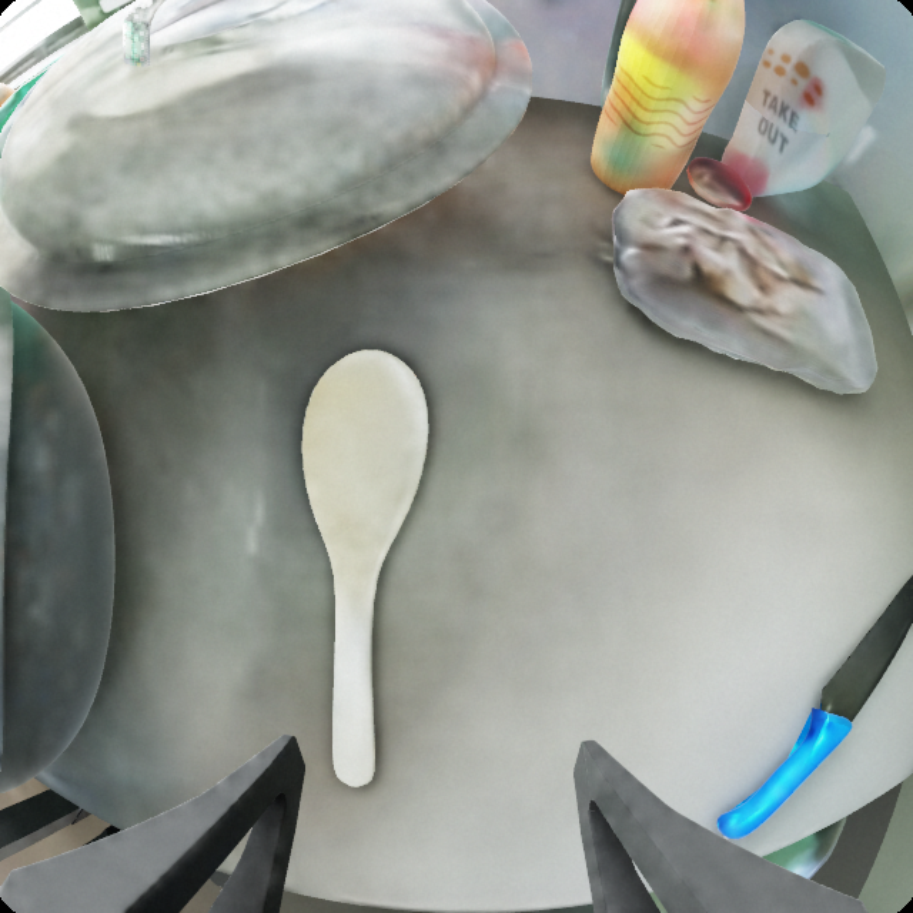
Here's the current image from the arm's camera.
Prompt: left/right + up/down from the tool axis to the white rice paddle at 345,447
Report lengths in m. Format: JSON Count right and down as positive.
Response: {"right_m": -0.06, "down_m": -0.04}

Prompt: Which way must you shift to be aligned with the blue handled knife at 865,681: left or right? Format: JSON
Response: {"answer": "right"}

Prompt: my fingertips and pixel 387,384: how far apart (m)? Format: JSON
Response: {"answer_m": 0.22}

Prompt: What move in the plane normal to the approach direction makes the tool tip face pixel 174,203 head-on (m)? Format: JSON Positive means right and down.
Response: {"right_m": -0.10, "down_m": -0.16}

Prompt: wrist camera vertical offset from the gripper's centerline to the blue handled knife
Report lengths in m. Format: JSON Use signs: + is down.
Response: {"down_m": 0.14}

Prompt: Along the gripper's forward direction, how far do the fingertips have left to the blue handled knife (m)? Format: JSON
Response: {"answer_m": 0.10}

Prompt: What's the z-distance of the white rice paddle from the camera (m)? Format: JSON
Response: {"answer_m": 0.26}

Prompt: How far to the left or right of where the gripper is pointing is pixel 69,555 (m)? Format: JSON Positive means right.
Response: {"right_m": -0.21}

